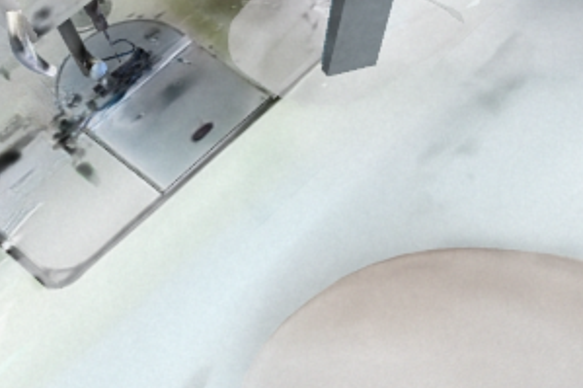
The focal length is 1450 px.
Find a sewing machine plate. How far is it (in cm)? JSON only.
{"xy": [166, 141], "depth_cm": 63.8}
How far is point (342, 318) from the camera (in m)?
0.543
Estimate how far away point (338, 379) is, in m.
0.520
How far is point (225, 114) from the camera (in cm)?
64.1
